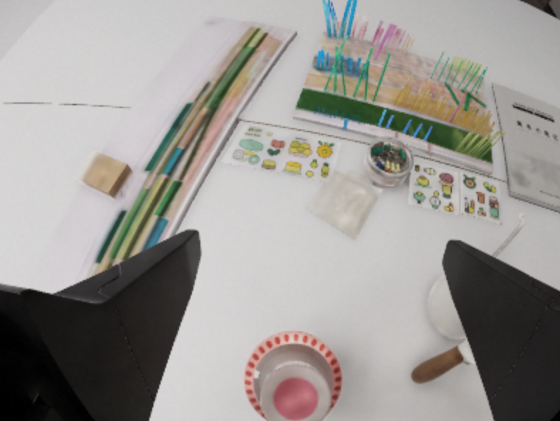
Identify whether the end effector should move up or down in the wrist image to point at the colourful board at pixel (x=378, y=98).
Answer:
Up
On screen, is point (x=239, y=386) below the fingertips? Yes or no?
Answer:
Yes
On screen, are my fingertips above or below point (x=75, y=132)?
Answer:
Below
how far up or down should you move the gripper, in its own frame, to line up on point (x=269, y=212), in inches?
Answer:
Down: 4.3 inches
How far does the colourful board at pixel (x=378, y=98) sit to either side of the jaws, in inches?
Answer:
Right: 4.3 inches
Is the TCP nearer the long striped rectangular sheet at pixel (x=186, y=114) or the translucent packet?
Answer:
The translucent packet
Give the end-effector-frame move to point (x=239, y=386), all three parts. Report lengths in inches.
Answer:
Left: 2.9 inches, down: 9.6 inches, forward: 4.7 inches
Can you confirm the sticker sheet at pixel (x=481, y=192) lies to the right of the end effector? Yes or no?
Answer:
Yes
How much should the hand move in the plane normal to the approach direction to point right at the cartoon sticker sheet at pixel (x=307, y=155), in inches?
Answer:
Right: 0.1 inches, down: 2.1 inches
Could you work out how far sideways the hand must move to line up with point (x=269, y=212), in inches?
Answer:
Left: 1.8 inches
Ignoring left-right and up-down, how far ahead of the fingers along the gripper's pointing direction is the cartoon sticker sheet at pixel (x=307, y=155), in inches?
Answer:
Approx. 13.1 inches
